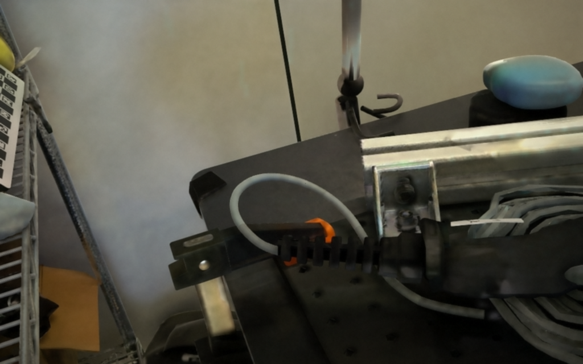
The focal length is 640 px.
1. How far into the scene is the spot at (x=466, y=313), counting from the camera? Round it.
14 in or so.
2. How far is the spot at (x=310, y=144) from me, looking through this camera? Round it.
Somewhere near 22 in.
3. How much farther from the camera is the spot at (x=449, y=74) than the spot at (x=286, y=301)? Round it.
36 in behind.
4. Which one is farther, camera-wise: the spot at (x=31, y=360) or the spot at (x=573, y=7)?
The spot at (x=573, y=7) is farther.
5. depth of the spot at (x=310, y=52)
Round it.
Its depth is about 47 in.
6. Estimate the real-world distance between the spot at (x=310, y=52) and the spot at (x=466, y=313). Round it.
Estimated: 35 in.
